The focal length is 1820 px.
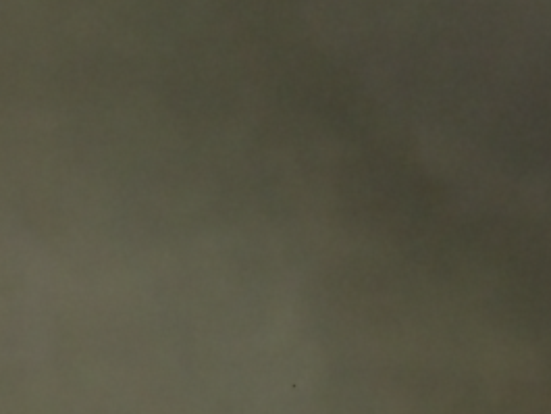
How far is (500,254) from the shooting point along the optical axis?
3.75 inches

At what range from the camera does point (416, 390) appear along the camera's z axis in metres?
0.097

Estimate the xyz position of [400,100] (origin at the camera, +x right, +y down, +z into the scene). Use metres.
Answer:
(0.006, -0.005, 0.092)

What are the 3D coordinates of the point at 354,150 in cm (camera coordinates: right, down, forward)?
(0.4, -0.3, 9.3)

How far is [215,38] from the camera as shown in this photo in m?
0.090

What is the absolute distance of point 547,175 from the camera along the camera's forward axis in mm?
94

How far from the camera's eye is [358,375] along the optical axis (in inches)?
3.81

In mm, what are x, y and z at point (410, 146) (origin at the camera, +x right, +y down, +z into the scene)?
(7, -3, 93)

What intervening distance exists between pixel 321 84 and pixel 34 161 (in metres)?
0.015

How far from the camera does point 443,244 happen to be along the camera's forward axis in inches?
3.73

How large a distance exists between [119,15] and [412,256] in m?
0.020

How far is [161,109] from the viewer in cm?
9.1

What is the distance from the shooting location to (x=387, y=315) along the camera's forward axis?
0.096 metres

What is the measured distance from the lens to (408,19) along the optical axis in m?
0.091
